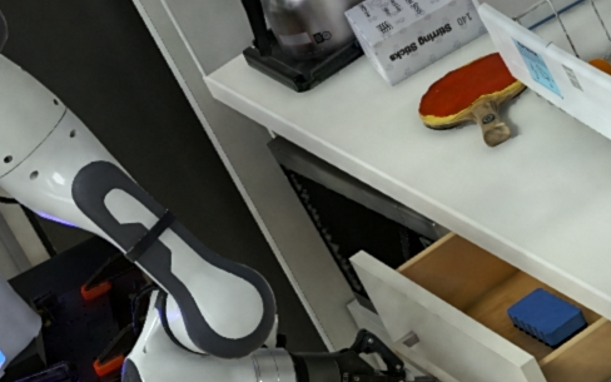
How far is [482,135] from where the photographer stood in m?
3.30

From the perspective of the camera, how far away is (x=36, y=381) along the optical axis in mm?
3306

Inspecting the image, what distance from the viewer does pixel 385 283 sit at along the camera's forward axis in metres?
3.19

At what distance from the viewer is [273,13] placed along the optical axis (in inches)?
145.21

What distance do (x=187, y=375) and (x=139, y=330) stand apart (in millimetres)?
132

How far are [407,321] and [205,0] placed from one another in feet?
2.69

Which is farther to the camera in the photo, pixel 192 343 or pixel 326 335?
pixel 326 335

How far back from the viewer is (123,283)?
351.8 cm

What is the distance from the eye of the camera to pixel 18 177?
288.9cm

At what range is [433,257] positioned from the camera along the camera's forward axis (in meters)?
3.27

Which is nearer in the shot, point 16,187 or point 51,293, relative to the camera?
point 16,187

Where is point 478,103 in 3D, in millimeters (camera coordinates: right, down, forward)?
(211, -107, 3352)

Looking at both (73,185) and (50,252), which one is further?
(50,252)

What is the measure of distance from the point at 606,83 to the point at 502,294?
440 millimetres

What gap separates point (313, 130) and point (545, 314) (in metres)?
0.52

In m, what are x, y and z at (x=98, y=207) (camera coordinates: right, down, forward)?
(-0.215, 0.017, 2.864)

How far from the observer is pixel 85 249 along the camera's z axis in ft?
12.01

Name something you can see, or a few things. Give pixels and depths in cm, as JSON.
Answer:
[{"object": "long white panel", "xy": [599, 97], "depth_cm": 298.4}]
